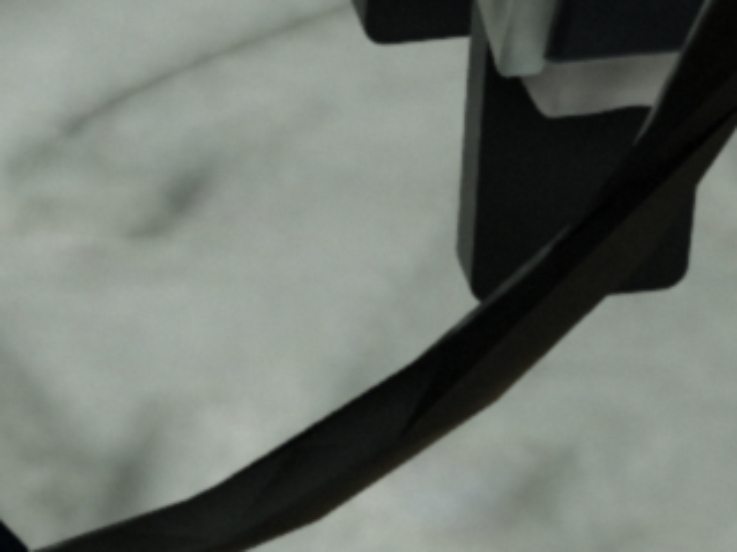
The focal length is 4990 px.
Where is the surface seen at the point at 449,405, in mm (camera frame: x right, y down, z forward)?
(5, 8, 306)

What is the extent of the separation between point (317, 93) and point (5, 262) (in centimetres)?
5.3

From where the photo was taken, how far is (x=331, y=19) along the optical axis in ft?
2.061

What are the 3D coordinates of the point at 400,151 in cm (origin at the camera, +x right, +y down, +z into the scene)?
(0.4, -1.5, 60.4)

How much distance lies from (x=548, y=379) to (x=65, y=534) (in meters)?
0.058

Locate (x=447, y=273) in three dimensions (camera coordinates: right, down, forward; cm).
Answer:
(0.9, 0.0, 58.5)

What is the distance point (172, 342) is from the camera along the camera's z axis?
22.55 inches

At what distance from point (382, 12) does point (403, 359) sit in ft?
0.222

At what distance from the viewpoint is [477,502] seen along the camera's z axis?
55.5cm

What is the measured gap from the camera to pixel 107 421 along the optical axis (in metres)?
0.564

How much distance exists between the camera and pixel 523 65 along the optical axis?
43.7 cm

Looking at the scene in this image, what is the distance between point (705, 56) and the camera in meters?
0.299

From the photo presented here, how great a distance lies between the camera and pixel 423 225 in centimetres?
59.2

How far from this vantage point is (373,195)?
59.5cm

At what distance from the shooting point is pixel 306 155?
60.1 centimetres
